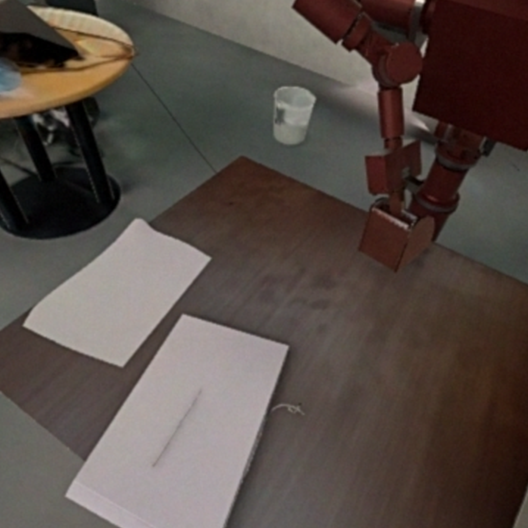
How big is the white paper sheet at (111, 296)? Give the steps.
Physical span ≈ 31.2 cm
Edges: (69, 348), (163, 234)
Span in pixels = √((163 - 69)² + (348 - 234)²) = 148 px
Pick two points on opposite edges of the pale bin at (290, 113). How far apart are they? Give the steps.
Physical span ≈ 37.4 cm
Edges: (294, 86), (294, 144)
Span in pixels = 144 - 86 = 58 px
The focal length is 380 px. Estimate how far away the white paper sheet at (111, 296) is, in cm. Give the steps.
Distance from the camera = focal length · physical span / span in pixels = 380 · 31.2 / 148 = 80.1 cm
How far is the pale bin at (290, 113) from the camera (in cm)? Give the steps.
Distance from the camera = focal length · physical span / span in pixels = 380 · 37.4 / 58 = 245.0 cm
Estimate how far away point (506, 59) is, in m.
0.70
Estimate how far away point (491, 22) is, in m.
0.66
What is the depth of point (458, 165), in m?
1.03
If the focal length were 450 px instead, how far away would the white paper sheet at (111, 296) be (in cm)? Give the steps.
Distance from the camera = focal length · physical span / span in pixels = 450 · 31.2 / 148 = 94.9 cm
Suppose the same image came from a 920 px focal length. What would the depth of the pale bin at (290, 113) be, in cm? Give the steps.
Distance from the camera = focal length · physical span / span in pixels = 920 · 37.4 / 58 = 593.2 cm
